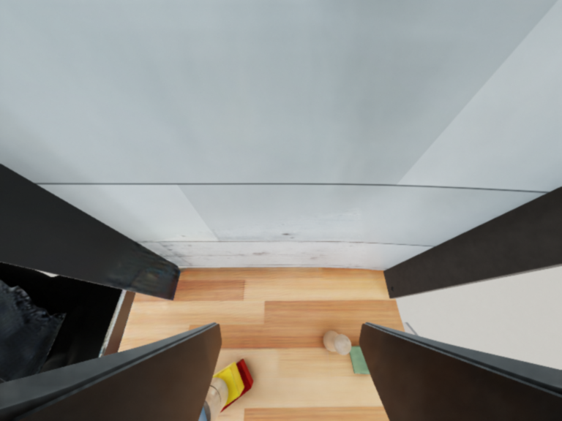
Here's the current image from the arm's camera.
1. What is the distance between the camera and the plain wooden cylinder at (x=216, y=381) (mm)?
204 millimeters
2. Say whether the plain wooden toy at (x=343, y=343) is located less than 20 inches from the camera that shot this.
Yep
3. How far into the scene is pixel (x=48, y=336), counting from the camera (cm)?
28.3 centimeters
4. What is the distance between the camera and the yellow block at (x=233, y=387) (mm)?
214 millimeters
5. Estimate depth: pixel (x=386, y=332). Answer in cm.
6.4 centimeters
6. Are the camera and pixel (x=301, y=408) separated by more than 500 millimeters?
Nope
